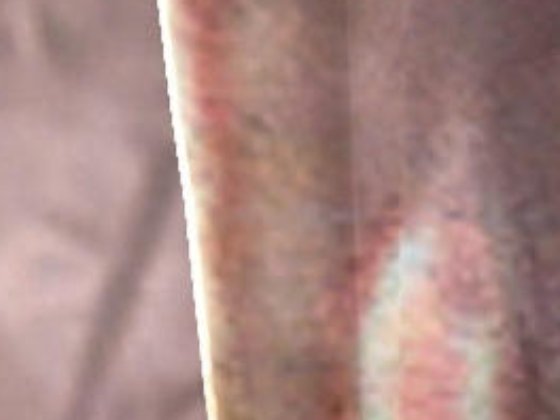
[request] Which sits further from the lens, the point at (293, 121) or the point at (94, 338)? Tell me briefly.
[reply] The point at (94, 338) is more distant.
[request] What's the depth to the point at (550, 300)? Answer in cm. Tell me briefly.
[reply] That's 11.1 centimeters.
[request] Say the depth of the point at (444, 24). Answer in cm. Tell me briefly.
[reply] 11.2 centimeters.
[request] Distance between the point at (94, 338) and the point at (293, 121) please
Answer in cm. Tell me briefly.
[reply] Close to 6.4 centimeters.
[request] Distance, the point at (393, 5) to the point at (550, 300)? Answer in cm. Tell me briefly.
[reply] About 2.7 centimeters apart.
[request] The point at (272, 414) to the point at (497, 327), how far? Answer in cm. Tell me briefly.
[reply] Close to 2.0 centimeters.
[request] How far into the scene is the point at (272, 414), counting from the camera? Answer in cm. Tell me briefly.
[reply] About 11.0 centimeters.
